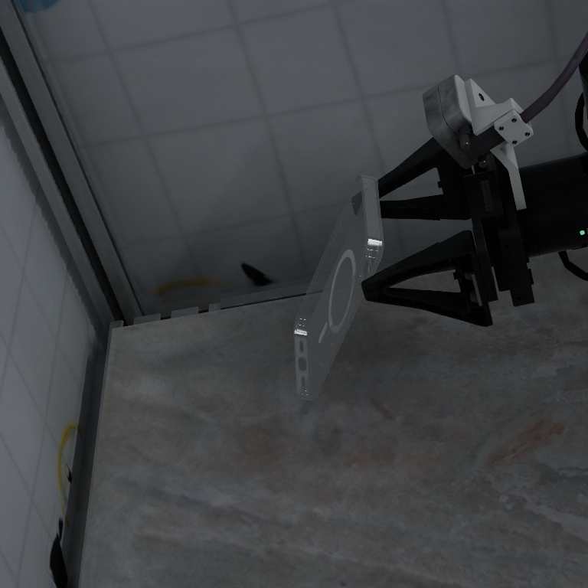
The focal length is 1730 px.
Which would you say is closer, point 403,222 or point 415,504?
point 415,504

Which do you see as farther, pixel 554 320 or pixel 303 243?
pixel 303 243

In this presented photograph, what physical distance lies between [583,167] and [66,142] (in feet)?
1.248

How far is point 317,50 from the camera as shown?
122.4 cm

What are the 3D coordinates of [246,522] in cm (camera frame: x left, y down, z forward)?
(3.1, 14.9, 112.5)

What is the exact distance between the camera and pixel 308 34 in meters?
1.216

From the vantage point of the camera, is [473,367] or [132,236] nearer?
[473,367]

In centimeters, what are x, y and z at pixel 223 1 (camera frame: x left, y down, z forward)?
(4.9, -20.3, 119.8)

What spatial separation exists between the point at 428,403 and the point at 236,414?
13.6cm

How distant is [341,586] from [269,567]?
0.052m

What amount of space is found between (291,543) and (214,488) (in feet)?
0.257

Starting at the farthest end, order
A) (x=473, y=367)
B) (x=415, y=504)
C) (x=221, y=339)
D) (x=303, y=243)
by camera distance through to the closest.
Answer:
(x=303, y=243), (x=221, y=339), (x=473, y=367), (x=415, y=504)

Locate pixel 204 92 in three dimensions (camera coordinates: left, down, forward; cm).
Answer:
(6.5, -14.6, 124.8)

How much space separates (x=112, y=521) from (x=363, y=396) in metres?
0.190

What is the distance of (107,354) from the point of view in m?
1.303

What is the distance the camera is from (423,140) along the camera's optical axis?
4.190ft

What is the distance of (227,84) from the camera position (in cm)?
124.4

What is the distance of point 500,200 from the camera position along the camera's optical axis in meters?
1.042

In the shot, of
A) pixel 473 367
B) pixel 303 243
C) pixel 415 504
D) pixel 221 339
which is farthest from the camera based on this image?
pixel 303 243

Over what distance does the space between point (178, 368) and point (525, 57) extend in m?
0.335

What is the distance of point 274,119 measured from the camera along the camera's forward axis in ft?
4.150

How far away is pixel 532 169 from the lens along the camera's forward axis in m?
1.065

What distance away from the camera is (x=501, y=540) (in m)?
1.064
